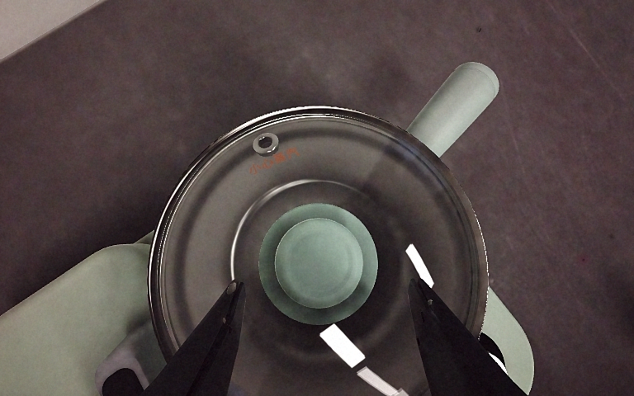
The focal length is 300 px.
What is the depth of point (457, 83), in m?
0.188
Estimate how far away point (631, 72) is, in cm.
32.7
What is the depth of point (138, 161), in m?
0.305
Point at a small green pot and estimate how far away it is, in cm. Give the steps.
Position in the image: (467, 92)
Edge pixels: (436, 90), (473, 120)
Span in pixels = sqrt((473 - 436)^2 + (120 - 90)^2) = 48 px
Physical span ≈ 3.0 cm
Depth = focal length * physical span / span in pixels = 300 * 3.0 / 48 = 18.8 cm
